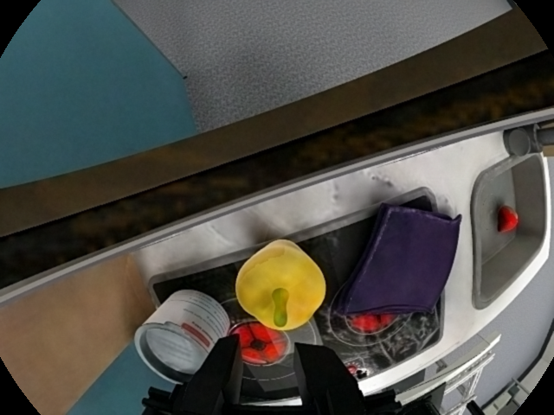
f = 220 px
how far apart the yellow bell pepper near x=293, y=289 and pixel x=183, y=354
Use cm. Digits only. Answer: 10.3
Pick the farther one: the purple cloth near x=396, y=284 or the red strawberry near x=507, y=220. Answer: red strawberry
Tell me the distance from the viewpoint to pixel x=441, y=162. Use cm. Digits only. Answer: 15.6
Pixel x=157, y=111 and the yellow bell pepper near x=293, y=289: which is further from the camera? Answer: pixel x=157, y=111
